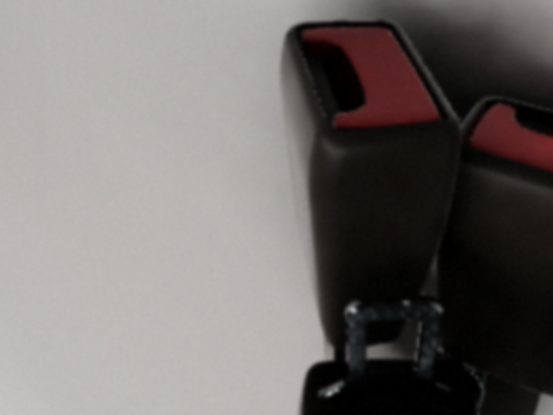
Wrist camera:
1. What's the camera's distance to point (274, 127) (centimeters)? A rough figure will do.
20 cm
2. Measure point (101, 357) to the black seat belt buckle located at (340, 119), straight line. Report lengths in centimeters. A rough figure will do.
26 cm
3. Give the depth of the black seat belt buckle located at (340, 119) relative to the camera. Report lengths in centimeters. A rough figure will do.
12 cm
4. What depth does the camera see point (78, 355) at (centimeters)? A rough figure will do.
35 cm
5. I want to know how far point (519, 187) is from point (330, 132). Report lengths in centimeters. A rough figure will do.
4 cm
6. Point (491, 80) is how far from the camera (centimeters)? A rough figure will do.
15 cm
